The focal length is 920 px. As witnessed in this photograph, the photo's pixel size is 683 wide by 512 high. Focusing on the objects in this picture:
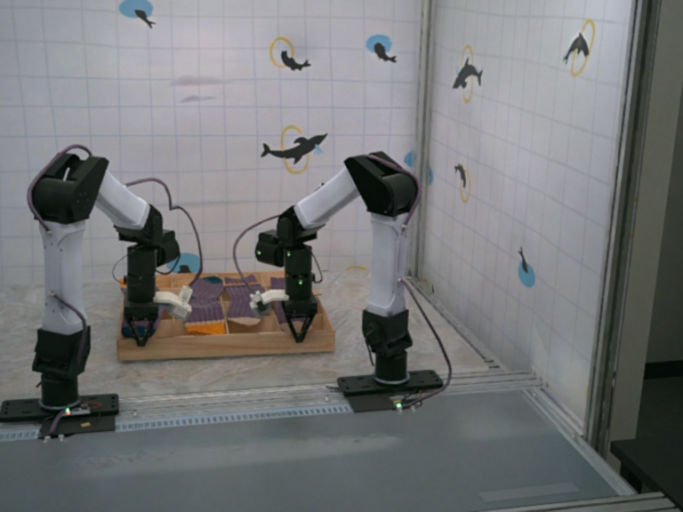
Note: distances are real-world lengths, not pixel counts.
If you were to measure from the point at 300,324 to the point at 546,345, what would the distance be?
20.71 inches

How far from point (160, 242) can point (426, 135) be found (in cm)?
92.7

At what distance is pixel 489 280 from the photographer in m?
2.095

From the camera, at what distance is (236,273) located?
7.572 ft

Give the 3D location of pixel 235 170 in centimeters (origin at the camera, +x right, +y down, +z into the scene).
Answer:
(-27.7, -22.4, 239.8)

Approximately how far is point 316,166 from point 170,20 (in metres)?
0.525

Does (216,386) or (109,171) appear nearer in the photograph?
(216,386)

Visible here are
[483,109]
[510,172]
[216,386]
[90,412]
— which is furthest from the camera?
[483,109]

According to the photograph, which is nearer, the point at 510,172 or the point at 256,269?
the point at 510,172

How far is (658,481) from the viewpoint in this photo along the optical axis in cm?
145.7

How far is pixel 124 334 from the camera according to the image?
75.22 inches

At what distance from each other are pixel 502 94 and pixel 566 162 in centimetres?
33.3

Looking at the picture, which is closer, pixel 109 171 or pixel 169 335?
pixel 169 335

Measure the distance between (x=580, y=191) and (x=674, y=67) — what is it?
53.9cm

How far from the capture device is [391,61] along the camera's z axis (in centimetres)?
241.0

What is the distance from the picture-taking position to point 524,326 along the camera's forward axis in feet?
6.299

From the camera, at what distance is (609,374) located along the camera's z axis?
61.41 inches

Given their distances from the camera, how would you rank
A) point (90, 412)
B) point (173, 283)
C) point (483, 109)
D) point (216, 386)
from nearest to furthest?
point (90, 412) < point (216, 386) < point (483, 109) < point (173, 283)

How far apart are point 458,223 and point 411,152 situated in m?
0.311

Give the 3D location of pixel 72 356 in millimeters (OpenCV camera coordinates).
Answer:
(-464, 173, 1589)

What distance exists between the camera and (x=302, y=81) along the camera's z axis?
7.788ft

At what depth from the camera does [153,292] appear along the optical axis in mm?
1814

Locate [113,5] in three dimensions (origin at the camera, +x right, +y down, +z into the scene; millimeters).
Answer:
(-549, -603, 2216)
